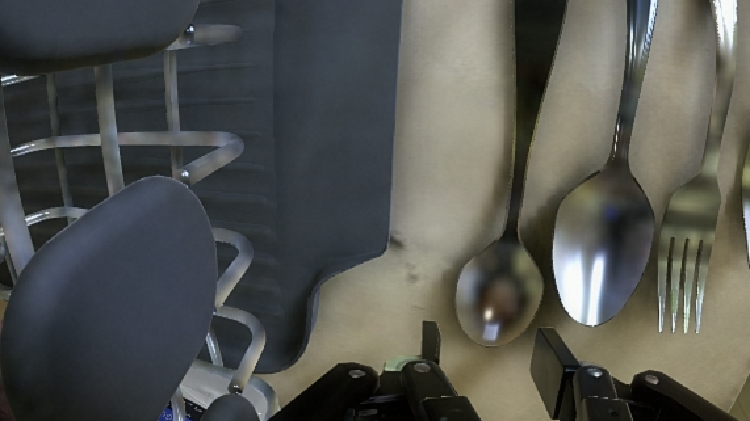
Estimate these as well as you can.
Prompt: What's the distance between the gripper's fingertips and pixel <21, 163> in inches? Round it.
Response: 10

